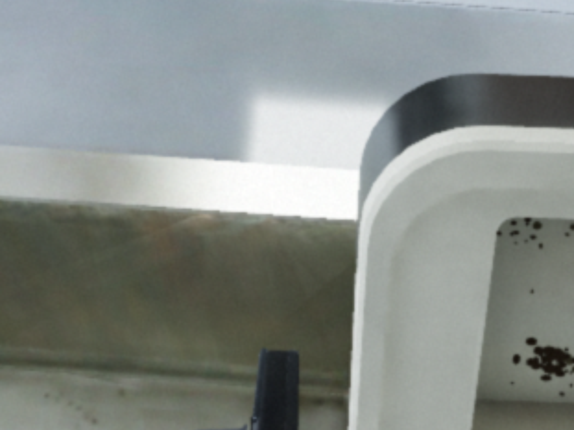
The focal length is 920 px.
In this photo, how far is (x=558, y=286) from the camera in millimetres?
231

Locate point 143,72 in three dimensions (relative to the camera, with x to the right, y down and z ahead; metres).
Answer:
(-0.056, -0.055, 0.361)

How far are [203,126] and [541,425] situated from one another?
17.2 centimetres

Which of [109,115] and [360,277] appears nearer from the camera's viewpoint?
[360,277]

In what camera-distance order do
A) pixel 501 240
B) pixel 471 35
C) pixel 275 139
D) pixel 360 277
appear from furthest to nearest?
1. pixel 471 35
2. pixel 275 139
3. pixel 501 240
4. pixel 360 277

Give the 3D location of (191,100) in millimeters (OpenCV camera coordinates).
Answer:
(-37, -44, 355)

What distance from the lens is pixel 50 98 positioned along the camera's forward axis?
0.35 meters

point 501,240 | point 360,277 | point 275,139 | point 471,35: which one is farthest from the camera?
point 471,35

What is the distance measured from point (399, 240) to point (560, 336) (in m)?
0.07

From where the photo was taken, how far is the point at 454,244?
18.9 cm

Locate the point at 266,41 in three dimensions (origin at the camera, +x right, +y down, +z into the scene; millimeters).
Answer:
(-8, -69, 369)

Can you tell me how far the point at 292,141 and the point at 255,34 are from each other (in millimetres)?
52

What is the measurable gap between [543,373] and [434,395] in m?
0.05

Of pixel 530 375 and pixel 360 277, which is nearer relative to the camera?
pixel 360 277

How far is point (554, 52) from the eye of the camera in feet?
1.21

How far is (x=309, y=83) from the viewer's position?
360mm

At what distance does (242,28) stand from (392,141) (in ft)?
0.65

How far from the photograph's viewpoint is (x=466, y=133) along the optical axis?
17.8 centimetres

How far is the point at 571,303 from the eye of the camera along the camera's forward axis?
23.3cm

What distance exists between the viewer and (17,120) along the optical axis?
13.77 inches

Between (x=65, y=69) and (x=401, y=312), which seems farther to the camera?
(x=65, y=69)

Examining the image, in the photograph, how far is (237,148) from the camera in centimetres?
34.6
